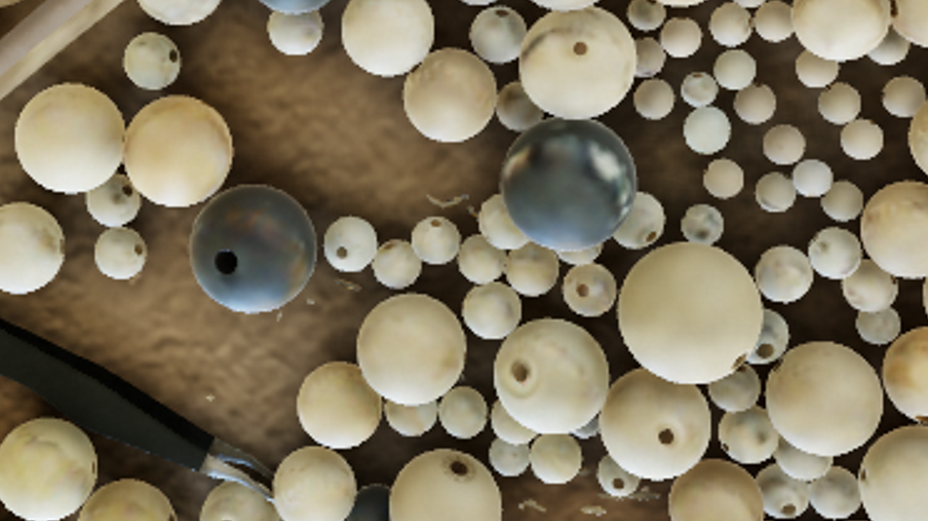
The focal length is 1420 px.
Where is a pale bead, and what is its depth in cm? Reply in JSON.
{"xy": [672, 327], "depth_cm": 28.9}
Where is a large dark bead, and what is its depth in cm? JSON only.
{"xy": [250, 253], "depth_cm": 30.0}
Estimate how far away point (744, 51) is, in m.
0.298
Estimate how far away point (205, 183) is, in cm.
30.5
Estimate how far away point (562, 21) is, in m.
0.285
